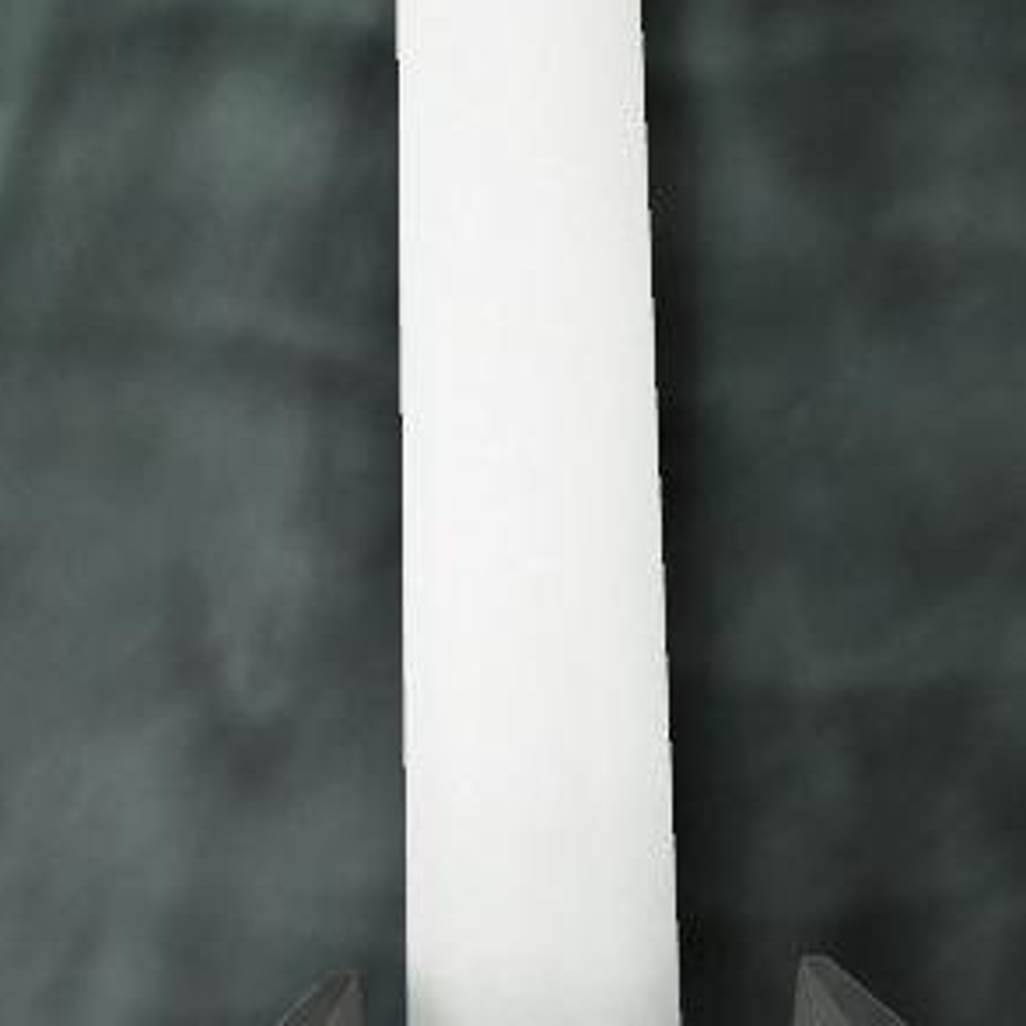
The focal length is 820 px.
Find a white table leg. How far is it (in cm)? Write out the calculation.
Location: (579, 898)
Endpoints: (402, 593), (661, 590)
Apparent size = √((661 - 402)² + (593 - 590)²) = 259 px
Real size ≈ 3.1 cm
Distance from the camera = focal length × real size / apparent size = 820 × 3.1 / 259 = 9.8 cm
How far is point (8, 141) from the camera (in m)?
0.118
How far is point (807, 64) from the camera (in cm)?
11.9
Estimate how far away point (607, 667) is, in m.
0.092
